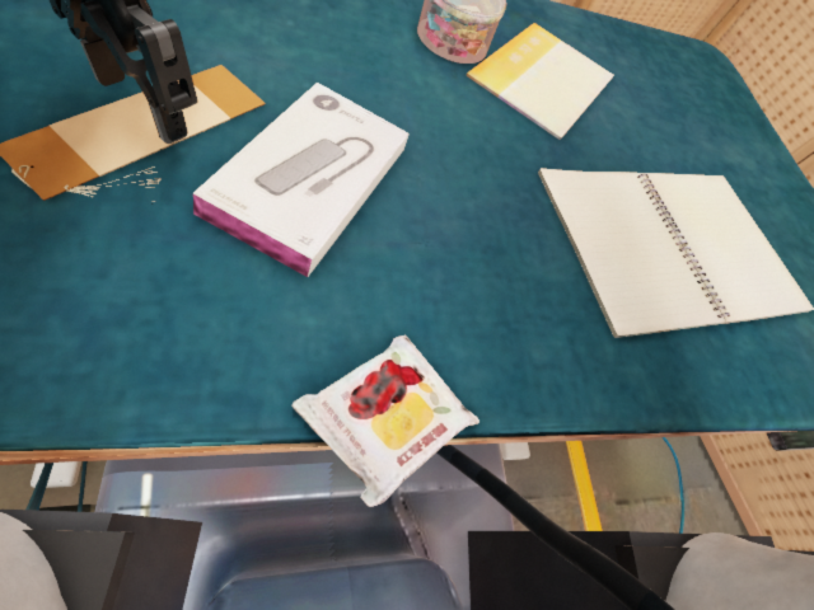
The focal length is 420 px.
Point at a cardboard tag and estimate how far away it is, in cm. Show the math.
Location: (80, 144)
Opposite edges: (19, 178), (255, 94)
Apparent size = sqrt((255 - 19)^2 + (178 - 94)^2) = 251 px
True size ≈ 21.4 cm
Distance from the camera = focal length * true size / apparent size = 420 * 21.4 / 251 = 35.8 cm
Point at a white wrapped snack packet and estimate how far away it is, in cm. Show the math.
Location: (388, 398)
Opposite edges: (337, 453), (435, 371)
Apparent size = sqrt((435 - 337)^2 + (453 - 371)^2) = 128 px
True size ≈ 9.6 cm
Distance from the camera = focal length * true size / apparent size = 420 * 9.6 / 128 = 31.5 cm
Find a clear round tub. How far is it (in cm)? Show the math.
Location: (454, 36)
Opposite edges: (418, 23), (489, 45)
Apparent size = sqrt((489 - 418)^2 + (45 - 23)^2) = 74 px
True size ≈ 9.6 cm
Distance from the camera = focal length * true size / apparent size = 420 * 9.6 / 74 = 54.5 cm
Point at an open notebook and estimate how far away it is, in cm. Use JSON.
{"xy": [695, 277], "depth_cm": 47.2}
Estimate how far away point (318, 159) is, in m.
0.39
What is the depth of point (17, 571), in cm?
20.3
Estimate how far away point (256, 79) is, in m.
0.45
